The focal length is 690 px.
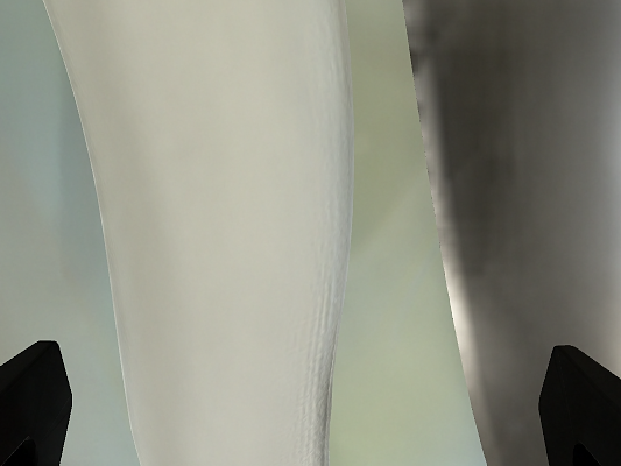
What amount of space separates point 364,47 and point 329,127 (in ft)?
0.130

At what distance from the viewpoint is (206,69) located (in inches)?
3.62

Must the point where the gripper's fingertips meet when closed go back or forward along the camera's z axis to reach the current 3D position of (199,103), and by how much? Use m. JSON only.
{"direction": "back", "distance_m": 0.018}

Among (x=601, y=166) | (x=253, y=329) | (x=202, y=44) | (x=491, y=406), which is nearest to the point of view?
(x=202, y=44)

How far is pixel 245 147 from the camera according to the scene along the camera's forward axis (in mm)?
97

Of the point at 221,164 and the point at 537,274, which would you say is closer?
the point at 221,164

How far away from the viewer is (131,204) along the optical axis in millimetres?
103

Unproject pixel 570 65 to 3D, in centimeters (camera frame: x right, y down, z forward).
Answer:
(4.9, -3.1, 13.0)

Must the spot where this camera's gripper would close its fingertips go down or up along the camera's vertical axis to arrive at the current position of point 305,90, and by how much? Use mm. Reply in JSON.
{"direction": "up", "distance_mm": 43}

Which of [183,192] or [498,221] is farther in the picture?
[498,221]

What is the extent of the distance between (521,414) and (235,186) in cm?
10.0

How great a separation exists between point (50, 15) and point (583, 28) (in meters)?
0.092

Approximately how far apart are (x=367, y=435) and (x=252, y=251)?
87mm

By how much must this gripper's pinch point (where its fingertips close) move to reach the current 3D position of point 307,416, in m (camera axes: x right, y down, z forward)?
(0.000, 0.012, 0.018)

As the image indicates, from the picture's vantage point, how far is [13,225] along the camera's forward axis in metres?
0.151

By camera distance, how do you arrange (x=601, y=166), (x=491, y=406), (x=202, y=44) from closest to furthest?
(x=202, y=44) → (x=601, y=166) → (x=491, y=406)

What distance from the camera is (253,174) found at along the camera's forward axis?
99 mm

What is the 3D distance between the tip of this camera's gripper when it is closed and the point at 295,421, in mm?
20

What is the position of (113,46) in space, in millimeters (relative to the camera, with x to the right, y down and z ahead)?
(-26, -25, 92)

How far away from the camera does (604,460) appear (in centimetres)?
8.9

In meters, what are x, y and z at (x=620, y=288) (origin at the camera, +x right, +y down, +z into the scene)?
(0.067, 0.012, 0.149)

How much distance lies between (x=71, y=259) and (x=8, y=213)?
0.054ft

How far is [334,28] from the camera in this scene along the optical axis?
0.102 metres

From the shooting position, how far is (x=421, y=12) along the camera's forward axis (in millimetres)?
126

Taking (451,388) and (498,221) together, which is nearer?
(498,221)

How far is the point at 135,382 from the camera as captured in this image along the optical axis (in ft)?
0.408
